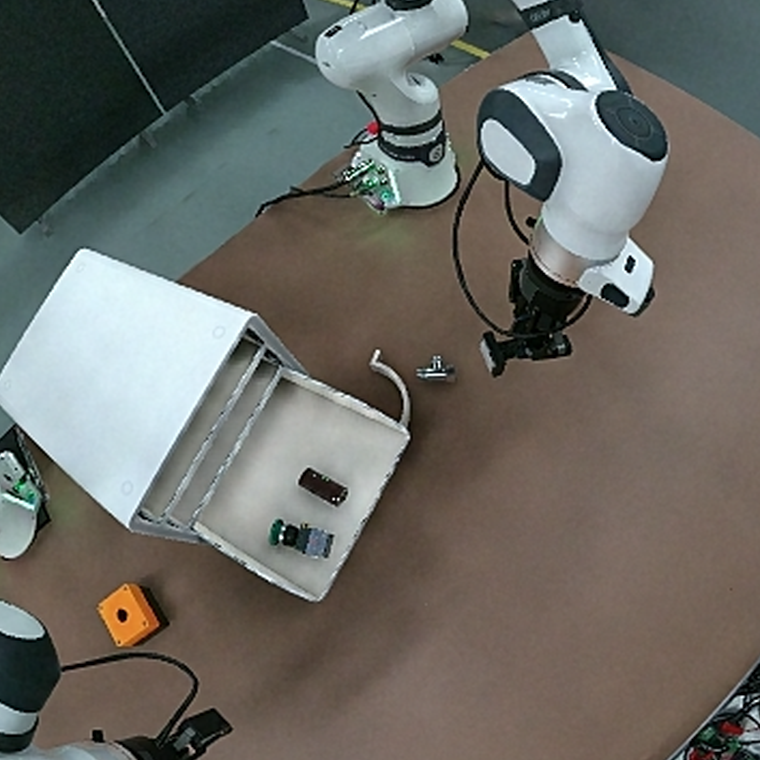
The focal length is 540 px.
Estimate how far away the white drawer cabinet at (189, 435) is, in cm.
62.0
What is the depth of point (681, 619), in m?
0.576
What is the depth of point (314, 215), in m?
1.054
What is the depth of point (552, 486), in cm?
71.7
